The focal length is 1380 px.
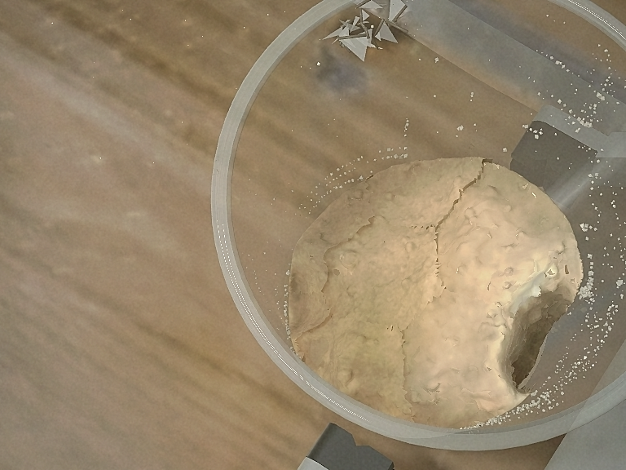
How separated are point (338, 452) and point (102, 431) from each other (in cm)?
8.6

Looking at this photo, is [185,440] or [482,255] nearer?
[482,255]

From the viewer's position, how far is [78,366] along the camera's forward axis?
37.2 centimetres

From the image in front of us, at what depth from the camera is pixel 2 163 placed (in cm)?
38.7

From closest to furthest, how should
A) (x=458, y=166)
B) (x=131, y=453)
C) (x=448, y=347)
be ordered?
(x=448, y=347) → (x=458, y=166) → (x=131, y=453)

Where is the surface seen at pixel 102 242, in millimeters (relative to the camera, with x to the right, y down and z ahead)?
(-58, 2, 381)

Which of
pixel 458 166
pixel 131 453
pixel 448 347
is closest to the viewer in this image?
pixel 448 347

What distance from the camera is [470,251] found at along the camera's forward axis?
0.327 m

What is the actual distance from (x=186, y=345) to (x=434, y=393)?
0.082 metres

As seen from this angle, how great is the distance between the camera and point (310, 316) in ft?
1.152

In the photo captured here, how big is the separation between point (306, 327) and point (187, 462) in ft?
0.174

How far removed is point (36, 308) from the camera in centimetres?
37.6

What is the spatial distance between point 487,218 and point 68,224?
122 mm

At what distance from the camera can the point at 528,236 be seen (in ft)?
1.071

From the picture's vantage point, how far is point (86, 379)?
1.219 feet

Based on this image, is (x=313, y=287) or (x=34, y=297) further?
(x=34, y=297)

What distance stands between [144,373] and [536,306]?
10.8cm

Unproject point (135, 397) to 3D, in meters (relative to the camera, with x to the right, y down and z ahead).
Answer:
(-0.048, 0.044, 0.370)

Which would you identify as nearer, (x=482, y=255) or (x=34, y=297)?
(x=482, y=255)

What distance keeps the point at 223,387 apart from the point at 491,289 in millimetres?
87

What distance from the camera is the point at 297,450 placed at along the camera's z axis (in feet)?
1.206

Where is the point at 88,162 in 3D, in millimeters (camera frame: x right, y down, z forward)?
(-63, -20, 387)

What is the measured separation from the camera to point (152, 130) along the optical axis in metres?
0.390
